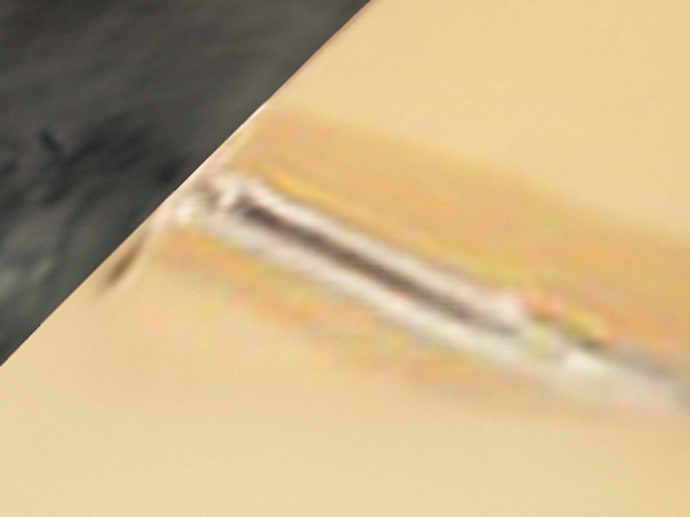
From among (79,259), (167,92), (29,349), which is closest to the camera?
(29,349)

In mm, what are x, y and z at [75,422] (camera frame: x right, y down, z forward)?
(-71, 43, 813)

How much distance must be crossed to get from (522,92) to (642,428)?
16.4cm

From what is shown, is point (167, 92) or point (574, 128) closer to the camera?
point (574, 128)

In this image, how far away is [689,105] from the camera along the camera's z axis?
0.885m

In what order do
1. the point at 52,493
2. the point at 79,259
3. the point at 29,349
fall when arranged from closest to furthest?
1. the point at 52,493
2. the point at 29,349
3. the point at 79,259

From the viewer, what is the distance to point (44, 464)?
802 millimetres

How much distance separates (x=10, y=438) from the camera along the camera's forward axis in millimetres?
813

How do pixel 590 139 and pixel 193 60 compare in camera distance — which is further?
pixel 193 60

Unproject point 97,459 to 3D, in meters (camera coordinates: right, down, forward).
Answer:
(-0.064, 0.052, 0.799)

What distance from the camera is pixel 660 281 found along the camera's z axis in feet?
2.685

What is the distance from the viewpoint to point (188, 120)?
1.397 metres

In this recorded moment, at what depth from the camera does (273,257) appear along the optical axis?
85.8cm

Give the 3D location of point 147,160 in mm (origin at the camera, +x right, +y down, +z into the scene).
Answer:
(-88, -44, 1378)

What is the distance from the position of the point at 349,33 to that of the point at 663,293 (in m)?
0.178

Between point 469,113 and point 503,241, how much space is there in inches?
2.65

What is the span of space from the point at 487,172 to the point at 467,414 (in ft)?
0.356

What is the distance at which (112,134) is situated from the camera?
4.592ft

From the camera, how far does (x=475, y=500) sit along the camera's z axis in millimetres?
760

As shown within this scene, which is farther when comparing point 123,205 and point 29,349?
point 123,205

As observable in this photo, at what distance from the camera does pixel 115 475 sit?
79.3 cm

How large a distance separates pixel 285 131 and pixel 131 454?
0.147 metres

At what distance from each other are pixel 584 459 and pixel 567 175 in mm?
125
